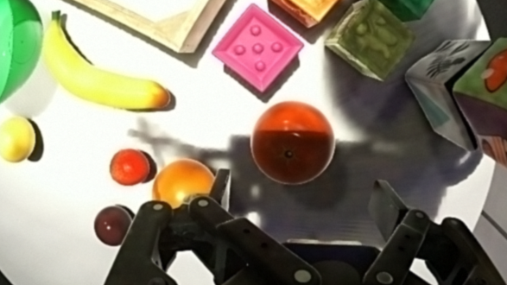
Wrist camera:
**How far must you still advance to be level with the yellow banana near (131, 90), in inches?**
3.4 inches

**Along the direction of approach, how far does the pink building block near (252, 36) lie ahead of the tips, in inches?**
2.8 inches

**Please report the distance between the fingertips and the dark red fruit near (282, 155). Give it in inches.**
2.1 inches

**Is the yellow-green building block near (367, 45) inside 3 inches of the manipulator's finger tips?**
no

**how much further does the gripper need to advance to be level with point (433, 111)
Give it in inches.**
3.5 inches

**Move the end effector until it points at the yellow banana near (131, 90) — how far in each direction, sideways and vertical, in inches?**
left 5.8 inches; up 1.8 inches

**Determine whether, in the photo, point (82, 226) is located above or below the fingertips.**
below

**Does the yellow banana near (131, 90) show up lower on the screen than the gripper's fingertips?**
no

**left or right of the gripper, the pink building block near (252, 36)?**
left

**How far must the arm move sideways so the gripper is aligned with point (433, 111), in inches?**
right 5.8 inches

